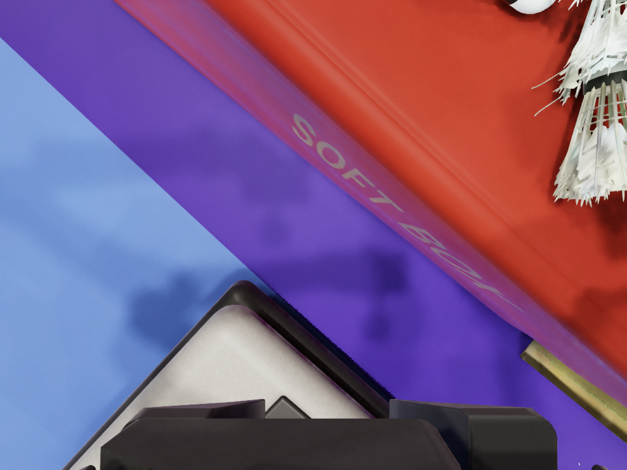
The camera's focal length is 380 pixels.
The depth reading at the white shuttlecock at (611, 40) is 7.3 inches.
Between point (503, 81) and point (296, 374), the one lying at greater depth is point (296, 374).
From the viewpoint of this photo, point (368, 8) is 8.6 inches away.
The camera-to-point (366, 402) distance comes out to 24.0 inches.
